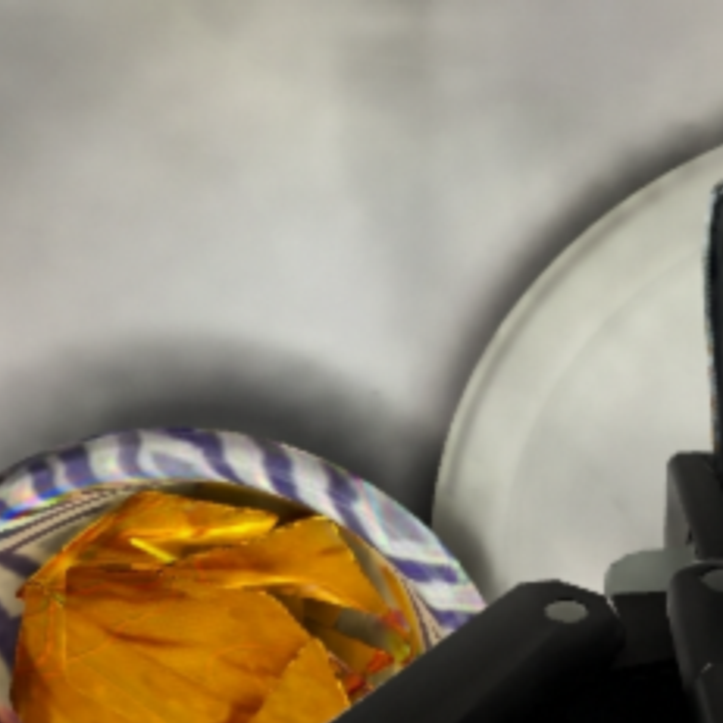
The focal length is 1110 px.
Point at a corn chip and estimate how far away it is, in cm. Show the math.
Position in the image: (195, 655)
Opposite edges: (65, 581), (268, 694)
Apparent span = sqrt((268 - 65)^2 + (694 - 581)^2) = 232 px
Physical span: about 5.7 cm
Distance from the camera = focal length * physical span / apparent span = 1110 * 5.7 / 232 = 27.3 cm
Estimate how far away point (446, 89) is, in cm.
25.0
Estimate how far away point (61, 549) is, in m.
0.288
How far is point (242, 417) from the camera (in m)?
0.280
